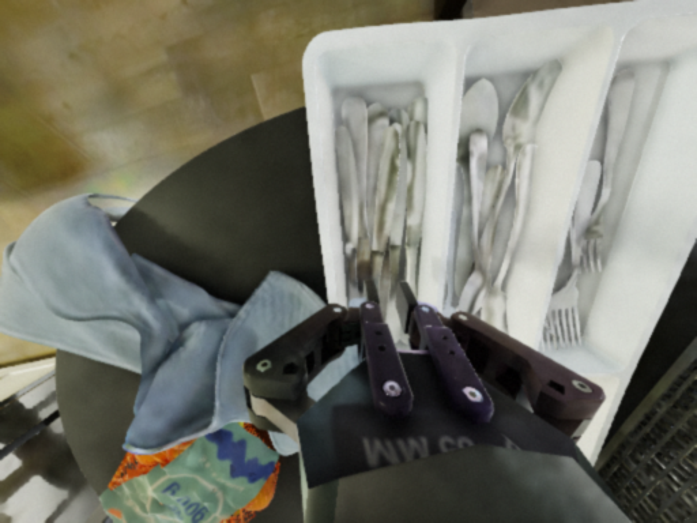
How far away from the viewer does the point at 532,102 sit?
17.5cm

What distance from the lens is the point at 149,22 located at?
2.445 feet

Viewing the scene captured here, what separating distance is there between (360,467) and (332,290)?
0.139 meters

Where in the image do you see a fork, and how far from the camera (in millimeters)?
(620, 94), 173 millimeters

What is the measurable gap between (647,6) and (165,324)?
1.377ft

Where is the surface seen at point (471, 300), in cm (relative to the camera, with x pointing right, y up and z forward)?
(11.8, -3.7, 21.1)

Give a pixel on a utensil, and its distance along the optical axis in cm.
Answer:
(498,308), 23.5 cm

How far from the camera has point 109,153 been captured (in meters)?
0.880

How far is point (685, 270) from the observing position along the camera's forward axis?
224mm

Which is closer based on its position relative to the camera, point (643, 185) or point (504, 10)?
point (643, 185)

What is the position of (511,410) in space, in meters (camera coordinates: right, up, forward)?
(0.054, -0.050, 0.073)

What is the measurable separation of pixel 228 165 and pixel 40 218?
0.689 ft

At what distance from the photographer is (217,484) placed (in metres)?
0.256

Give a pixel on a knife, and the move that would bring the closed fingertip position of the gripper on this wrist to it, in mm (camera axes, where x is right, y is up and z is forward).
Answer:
(380,233), offset (1, 49, 31)

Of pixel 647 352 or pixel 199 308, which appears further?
pixel 647 352

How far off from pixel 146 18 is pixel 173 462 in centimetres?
125.4

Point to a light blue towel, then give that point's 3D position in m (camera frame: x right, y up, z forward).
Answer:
(143, 309), at (-0.190, -0.045, 0.204)

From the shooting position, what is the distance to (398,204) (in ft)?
0.656

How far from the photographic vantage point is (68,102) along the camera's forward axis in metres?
0.827

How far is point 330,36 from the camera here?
5.30 inches

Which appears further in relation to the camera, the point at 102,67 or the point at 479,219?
the point at 102,67
